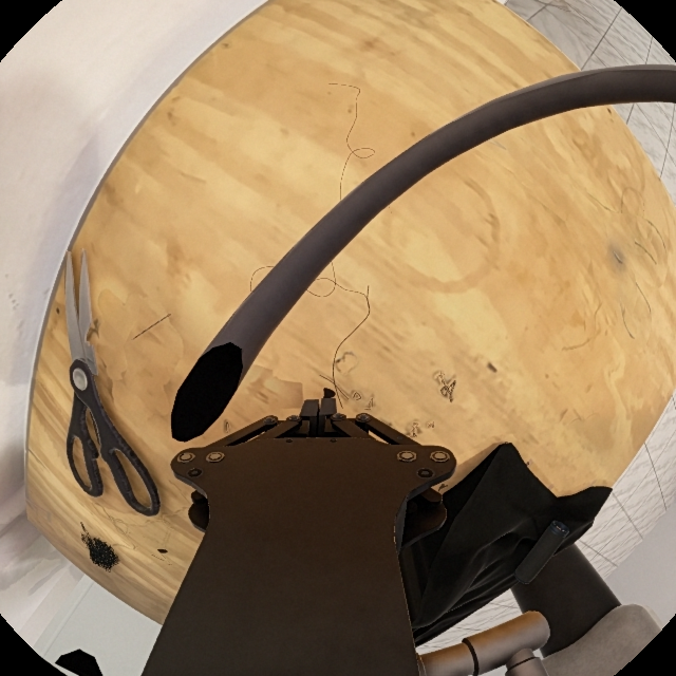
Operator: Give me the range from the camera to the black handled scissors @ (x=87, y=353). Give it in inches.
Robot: 6.3 inches
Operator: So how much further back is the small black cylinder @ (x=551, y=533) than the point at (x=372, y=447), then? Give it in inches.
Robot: 2.8 inches
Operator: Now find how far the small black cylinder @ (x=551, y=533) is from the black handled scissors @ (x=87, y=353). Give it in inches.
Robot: 14.9 inches
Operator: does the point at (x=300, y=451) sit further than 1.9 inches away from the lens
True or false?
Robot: True
